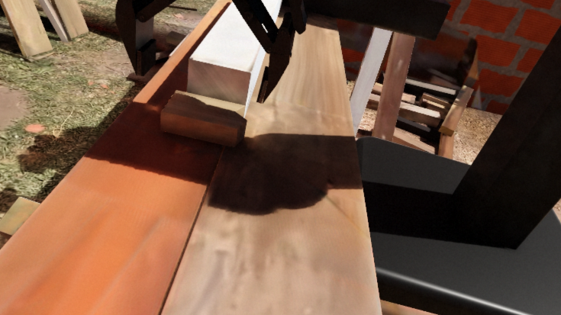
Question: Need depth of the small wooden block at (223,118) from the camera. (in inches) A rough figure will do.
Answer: Around 13 inches

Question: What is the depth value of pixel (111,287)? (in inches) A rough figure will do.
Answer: Around 8 inches

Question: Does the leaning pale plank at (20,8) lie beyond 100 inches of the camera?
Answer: No

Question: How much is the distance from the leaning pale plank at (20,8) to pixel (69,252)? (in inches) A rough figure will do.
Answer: Around 75 inches

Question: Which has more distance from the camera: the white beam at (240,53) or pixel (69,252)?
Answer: The white beam at (240,53)

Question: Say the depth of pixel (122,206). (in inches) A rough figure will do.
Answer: Around 10 inches

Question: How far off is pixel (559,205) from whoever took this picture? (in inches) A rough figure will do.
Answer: Around 64 inches

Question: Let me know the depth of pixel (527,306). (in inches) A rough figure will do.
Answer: Around 32 inches

